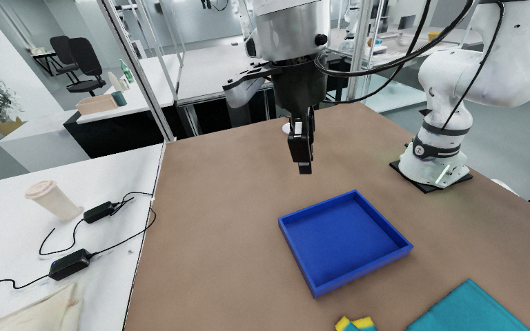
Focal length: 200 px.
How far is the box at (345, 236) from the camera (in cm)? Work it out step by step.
Physical span ~ 22.7 cm
Edge pixels: (328, 199), (364, 275)
Span in the image = sqrt((364 - 328)**2 + (275 - 199)**2) = 84 px
Distance = focal length * physical span / span in the image = 200 * 22.7 / 84 = 54.0 cm
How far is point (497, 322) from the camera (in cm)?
41.3
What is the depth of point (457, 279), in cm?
48.2
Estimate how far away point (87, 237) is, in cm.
69.4
